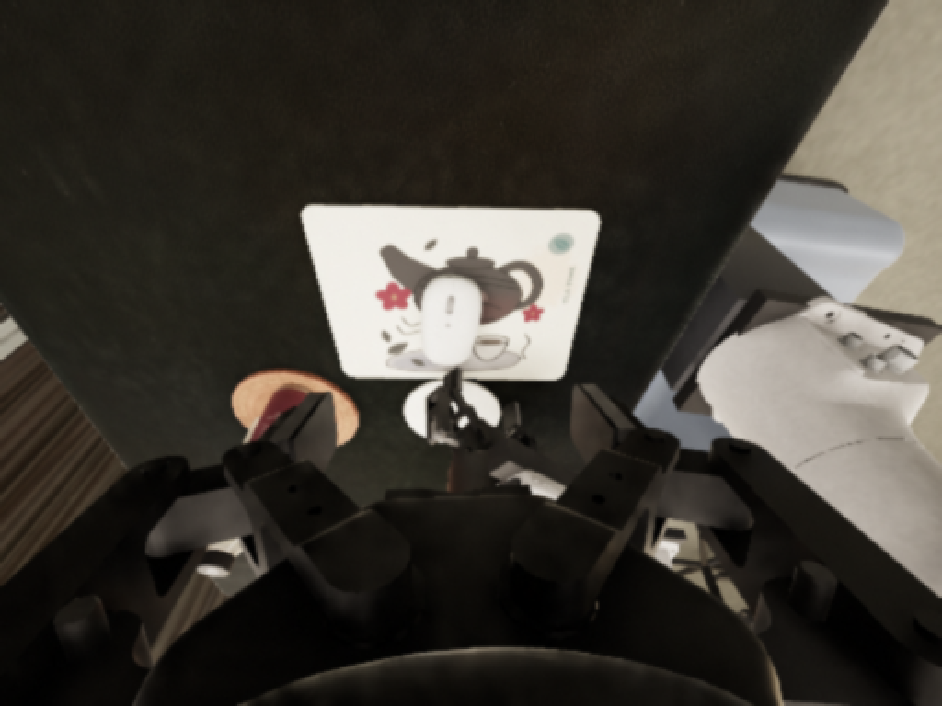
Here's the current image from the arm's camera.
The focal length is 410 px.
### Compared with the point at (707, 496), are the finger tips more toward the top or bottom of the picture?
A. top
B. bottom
A.

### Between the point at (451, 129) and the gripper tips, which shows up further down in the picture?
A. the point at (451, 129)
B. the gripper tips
B.

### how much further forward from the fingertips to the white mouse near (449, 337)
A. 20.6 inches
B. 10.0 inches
B.

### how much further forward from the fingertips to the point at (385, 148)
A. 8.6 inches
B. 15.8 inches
A.

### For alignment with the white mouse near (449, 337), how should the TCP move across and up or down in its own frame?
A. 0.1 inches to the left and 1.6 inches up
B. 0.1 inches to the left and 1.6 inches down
B.

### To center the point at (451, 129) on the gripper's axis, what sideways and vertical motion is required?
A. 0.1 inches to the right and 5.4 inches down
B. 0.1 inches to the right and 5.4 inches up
B.

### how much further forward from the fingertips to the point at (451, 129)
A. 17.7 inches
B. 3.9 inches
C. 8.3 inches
C.

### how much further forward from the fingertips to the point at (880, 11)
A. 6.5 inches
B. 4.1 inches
A.

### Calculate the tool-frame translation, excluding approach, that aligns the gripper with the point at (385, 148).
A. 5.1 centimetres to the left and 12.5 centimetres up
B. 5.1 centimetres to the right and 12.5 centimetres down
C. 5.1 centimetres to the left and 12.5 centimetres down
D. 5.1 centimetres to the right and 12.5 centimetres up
A.

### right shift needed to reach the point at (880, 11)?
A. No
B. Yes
B.

